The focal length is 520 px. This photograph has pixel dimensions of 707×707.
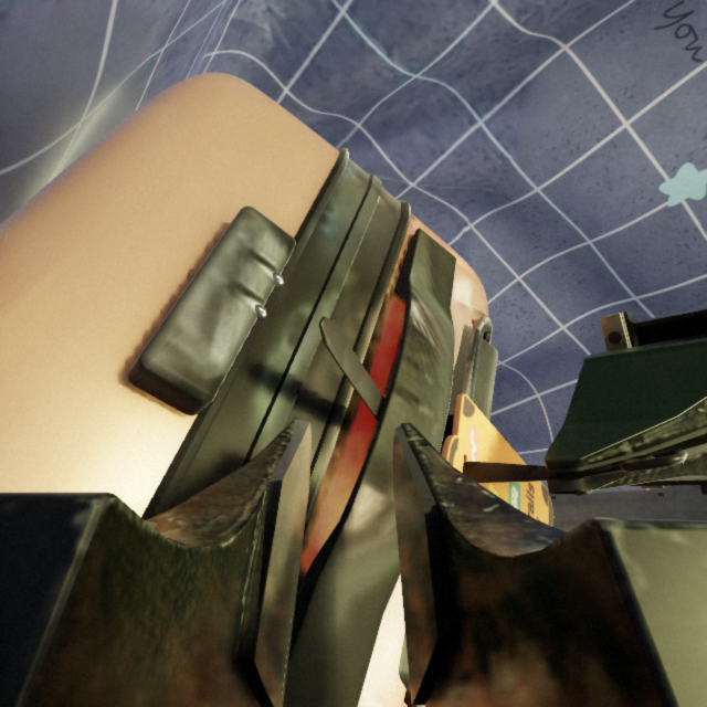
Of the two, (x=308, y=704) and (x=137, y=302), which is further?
(x=137, y=302)

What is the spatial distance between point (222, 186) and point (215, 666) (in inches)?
7.11

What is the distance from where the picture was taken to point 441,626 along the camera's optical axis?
0.076 meters

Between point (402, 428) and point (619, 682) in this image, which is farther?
point (402, 428)

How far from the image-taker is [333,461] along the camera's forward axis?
0.184 m

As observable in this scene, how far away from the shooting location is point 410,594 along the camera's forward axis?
110mm

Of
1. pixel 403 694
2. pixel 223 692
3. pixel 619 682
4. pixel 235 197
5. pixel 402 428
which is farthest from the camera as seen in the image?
pixel 235 197

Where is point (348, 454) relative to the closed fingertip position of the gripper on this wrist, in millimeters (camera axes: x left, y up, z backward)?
(1, -19, -47)

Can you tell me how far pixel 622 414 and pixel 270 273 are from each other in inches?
5.26

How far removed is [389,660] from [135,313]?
0.136m

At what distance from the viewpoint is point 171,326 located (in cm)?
15.2

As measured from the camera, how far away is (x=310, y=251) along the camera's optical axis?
217mm

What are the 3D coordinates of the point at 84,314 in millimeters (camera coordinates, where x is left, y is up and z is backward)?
(80, 12, -156)

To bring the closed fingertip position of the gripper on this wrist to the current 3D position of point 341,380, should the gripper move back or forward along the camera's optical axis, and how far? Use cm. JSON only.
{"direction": "forward", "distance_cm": 5.8}

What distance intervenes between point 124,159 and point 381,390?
0.129m

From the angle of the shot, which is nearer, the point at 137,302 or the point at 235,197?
the point at 137,302

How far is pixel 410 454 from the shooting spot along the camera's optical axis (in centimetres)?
11.2

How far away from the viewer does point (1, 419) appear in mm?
133

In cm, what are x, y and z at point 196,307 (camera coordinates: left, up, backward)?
(4.8, 1.4, -15.9)

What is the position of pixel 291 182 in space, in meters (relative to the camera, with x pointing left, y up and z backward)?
(0.027, 0.074, -0.228)

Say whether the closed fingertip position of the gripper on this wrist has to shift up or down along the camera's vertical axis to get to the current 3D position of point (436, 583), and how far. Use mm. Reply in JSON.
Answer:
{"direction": "down", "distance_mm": 18}

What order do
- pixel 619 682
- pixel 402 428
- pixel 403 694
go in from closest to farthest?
pixel 619 682, pixel 402 428, pixel 403 694

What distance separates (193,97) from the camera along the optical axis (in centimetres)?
22.4

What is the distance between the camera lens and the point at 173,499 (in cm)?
14.7

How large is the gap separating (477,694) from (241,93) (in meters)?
0.245

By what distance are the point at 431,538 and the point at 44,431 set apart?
107 mm

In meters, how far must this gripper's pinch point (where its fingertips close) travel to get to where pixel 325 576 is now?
0.048
